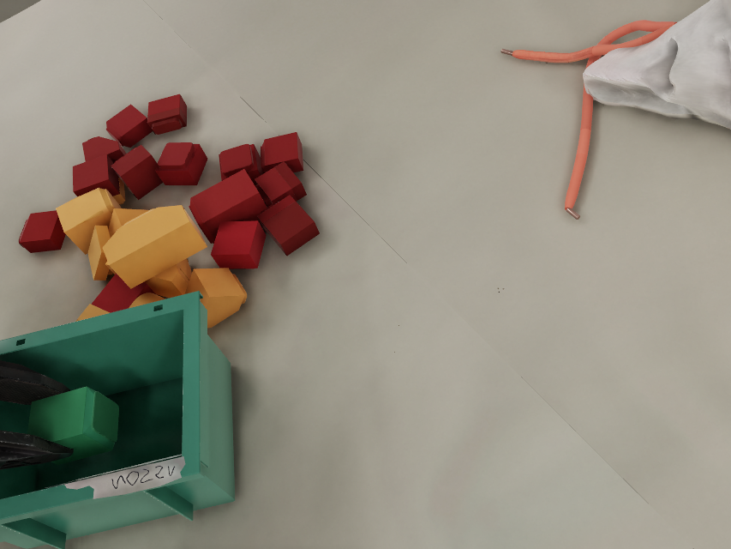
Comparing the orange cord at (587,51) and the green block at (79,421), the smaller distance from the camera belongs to the green block.
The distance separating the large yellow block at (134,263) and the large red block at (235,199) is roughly 9.2 cm.
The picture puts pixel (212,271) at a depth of 52.7 cm.
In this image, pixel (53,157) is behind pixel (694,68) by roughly 18.8 cm.
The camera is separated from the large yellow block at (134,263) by 50.6 cm.
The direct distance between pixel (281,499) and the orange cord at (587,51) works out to 43.0 cm.
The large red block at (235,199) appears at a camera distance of 55.0 cm.
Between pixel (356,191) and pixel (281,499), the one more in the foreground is pixel (281,499).
